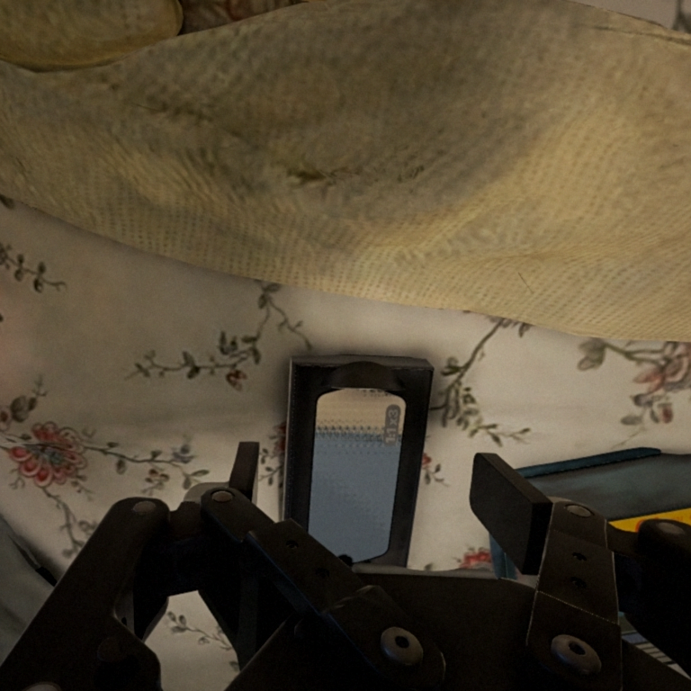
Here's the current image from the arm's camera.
fingertips to point (36, 355) along approach axis:
25 millimeters.
point (36, 355) lateral offset from the fingertips:
133 millimeters left.
point (453, 443) L/R of the fingertips:
Right.
